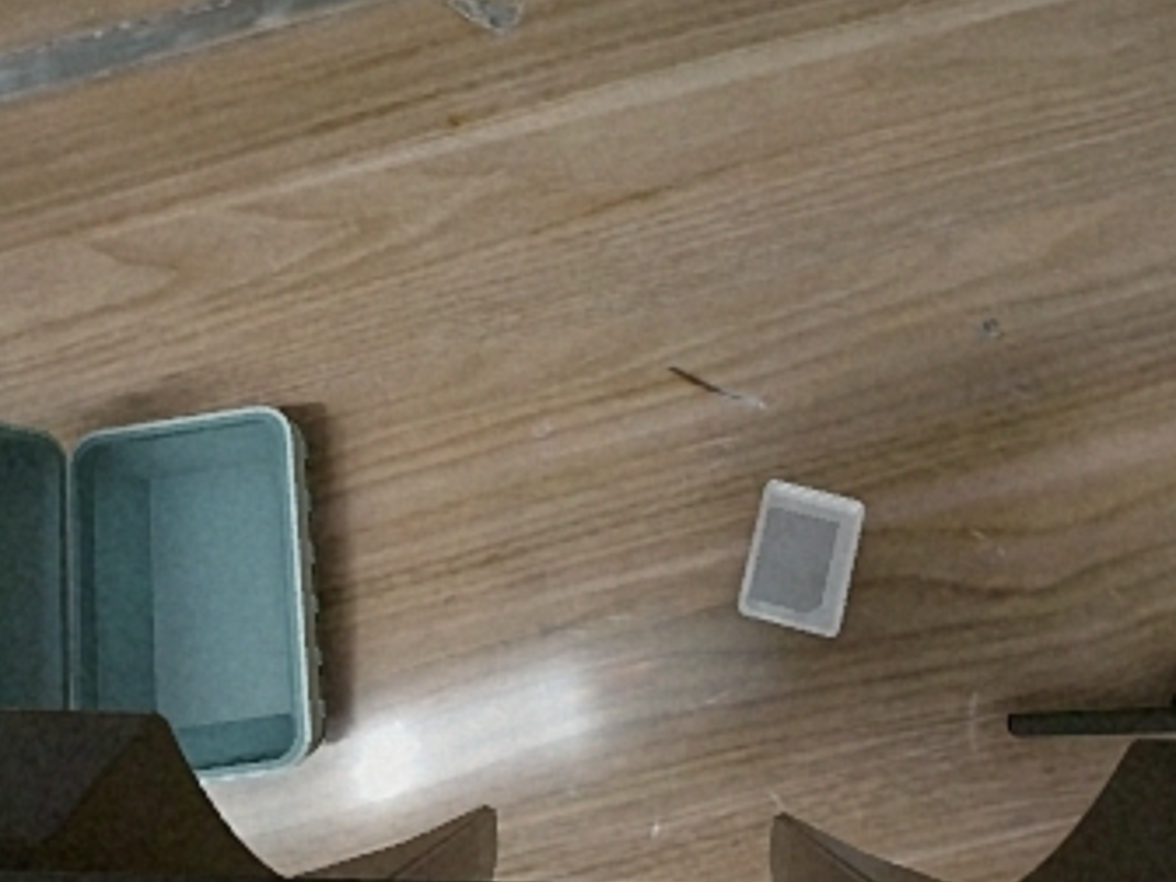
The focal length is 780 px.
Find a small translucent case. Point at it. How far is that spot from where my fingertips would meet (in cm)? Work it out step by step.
Where the fingertips would meet: at (634, 830), depth ≈ 14.9 cm
Small translucent case: at (810, 561), depth ≈ 26.0 cm
Ahead = object depth - fingertip depth = 26.0 - 14.9 = 11.1 cm
Right of the fingertips ≈ 5.7 cm
Down from the fingertips ≈ -3.2 cm
Total distance = √(ahead² + right² + down²) = √(11.1² + 5.7² + (-3.2)²) = 12.9 cm
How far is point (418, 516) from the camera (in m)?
0.276
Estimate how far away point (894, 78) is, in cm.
29.6
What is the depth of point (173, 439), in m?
0.270
